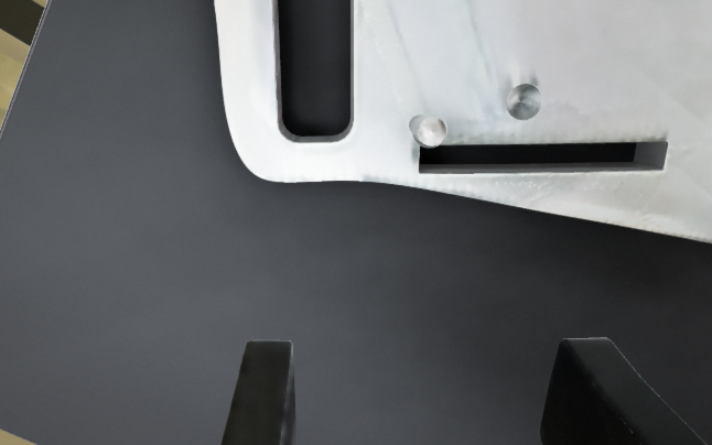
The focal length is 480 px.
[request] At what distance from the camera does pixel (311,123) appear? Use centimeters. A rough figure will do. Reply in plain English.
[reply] Around 20 cm.
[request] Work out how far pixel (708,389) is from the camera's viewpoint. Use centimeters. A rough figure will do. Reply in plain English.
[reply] 25 cm, roughly.
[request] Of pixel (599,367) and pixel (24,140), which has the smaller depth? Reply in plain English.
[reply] The closer one is pixel (599,367).
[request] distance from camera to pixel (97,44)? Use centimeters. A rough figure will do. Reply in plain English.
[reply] Looks like 19 cm.
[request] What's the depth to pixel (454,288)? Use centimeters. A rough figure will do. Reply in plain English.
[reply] 22 cm, roughly.
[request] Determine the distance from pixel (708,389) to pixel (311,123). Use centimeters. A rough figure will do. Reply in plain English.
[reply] Looks like 23 cm.
